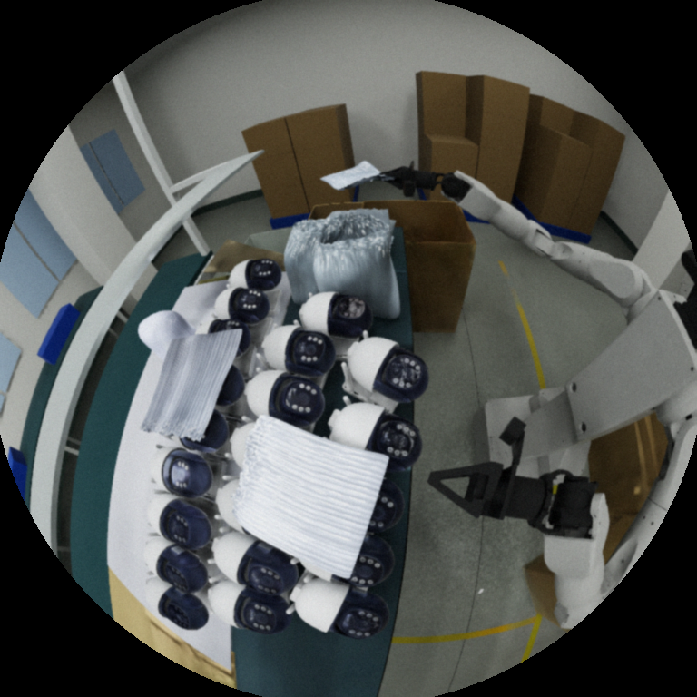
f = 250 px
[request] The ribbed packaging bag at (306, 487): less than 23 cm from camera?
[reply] nope
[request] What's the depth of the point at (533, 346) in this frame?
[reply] 144.0 cm
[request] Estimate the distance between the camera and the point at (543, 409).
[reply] 70.5 cm
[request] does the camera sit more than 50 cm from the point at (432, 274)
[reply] yep
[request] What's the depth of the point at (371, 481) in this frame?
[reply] 33.7 cm
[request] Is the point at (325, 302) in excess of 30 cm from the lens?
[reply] yep
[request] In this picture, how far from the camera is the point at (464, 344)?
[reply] 153.5 cm
